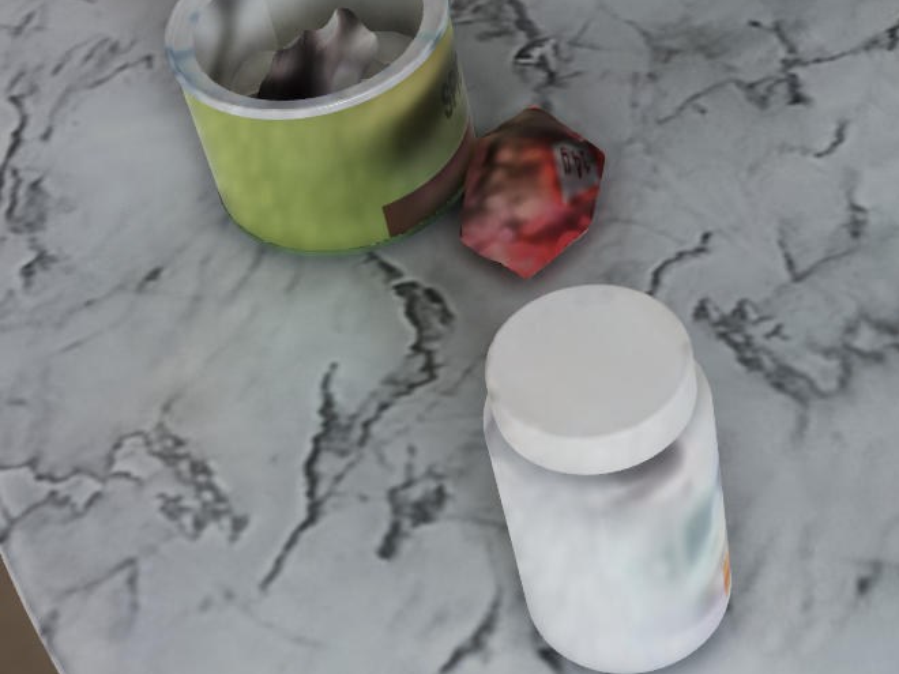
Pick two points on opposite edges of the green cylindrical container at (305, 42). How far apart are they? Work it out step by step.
Physical size ≈ 8.1 cm
Opposite edges: (196, 125), (458, 59)
Size in the image = √((458 − 196)² + (125 − 59)²) = 270 px
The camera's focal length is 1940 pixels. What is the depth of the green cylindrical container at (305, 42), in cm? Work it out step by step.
Depth = focal length × physical size / size in the image = 1940 × 8.1 / 270 = 58.2 cm
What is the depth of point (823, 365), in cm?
54.6
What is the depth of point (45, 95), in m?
0.671
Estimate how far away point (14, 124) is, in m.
0.663
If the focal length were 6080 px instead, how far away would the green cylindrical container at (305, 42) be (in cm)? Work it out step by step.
Depth = focal length × physical size / size in the image = 6080 × 8.1 / 270 = 182.4 cm
